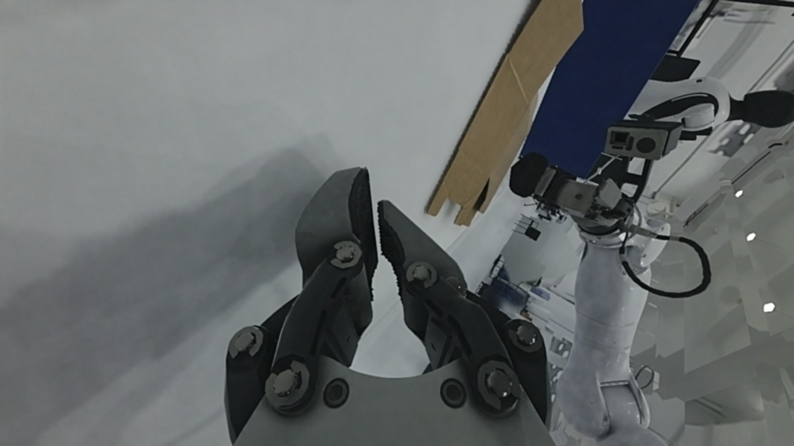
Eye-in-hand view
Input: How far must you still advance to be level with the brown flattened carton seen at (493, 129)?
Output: about 135 mm
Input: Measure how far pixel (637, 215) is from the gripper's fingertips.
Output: about 437 mm
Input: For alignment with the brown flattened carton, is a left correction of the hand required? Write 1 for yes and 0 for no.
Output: 0
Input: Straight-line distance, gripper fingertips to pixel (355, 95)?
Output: about 46 mm
